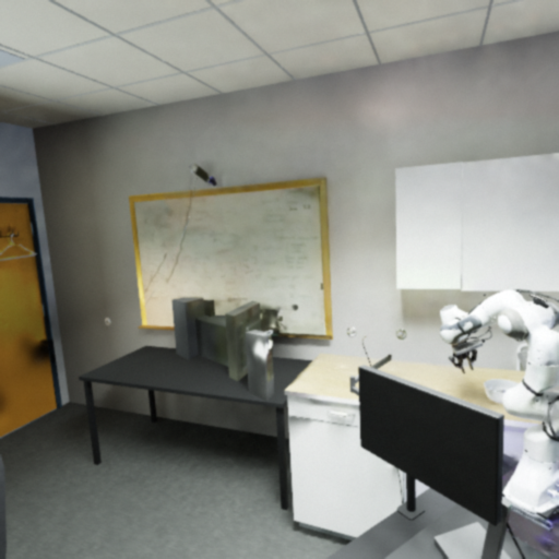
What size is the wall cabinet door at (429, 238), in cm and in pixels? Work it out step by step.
Physical size ≈ 75.4 cm
Endpoints: (429, 165), (429, 289)
Size in pixels = 289 − 165 = 124 px
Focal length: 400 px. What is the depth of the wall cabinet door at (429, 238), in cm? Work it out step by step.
Depth = focal length × physical size ÷ size in pixels = 400 × 75.4 ÷ 124 = 243.2 cm
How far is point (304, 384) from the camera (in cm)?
229.5
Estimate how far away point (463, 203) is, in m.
2.352
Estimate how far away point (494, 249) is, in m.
2.334
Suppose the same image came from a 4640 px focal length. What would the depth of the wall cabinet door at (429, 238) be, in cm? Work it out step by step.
Depth = focal length × physical size ÷ size in pixels = 4640 × 75.4 ÷ 124 = 2821.4 cm
